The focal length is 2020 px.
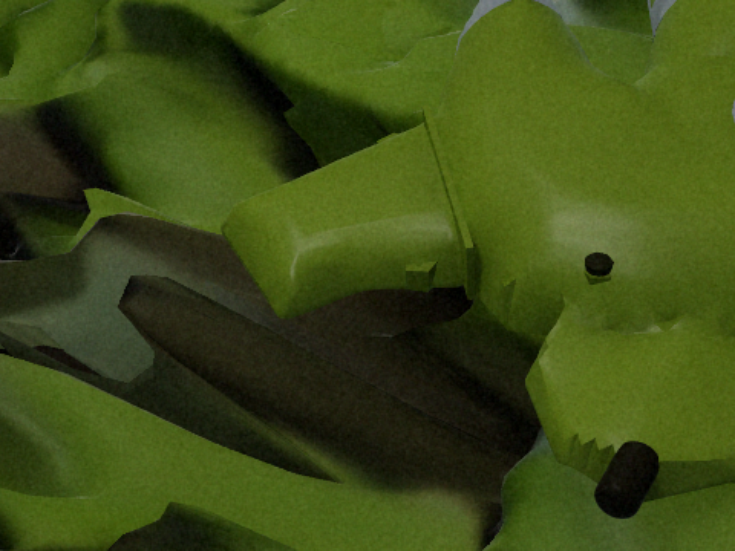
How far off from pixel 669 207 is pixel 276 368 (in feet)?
0.235

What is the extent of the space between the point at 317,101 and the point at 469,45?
43mm

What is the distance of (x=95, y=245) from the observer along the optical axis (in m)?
0.355

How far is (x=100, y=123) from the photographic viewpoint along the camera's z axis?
0.402 m

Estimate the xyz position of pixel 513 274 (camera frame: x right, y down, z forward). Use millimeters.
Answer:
(22, 0, 307)

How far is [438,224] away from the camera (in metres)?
0.318

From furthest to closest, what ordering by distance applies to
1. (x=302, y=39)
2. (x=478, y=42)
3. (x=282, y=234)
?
(x=302, y=39) > (x=478, y=42) > (x=282, y=234)

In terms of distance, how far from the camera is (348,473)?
1.094 feet

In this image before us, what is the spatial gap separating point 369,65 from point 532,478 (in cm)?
10.8

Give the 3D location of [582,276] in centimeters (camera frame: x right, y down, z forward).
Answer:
(3.2, 0.0, 30.3)

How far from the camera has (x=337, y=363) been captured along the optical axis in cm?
35.4

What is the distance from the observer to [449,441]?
1.113ft

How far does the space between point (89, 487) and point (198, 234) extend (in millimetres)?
59

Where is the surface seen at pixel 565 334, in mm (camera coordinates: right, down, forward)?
(30, 9, 302)

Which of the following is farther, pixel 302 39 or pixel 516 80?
pixel 302 39

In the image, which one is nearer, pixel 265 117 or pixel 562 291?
pixel 562 291

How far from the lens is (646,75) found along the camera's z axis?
34.0 centimetres

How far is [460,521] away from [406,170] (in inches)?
2.26

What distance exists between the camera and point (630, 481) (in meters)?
0.277

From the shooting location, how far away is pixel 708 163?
31.2 cm

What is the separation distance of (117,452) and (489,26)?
0.316 ft

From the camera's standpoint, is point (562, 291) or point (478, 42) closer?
point (562, 291)

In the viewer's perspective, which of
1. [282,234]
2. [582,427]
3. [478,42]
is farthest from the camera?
[478,42]
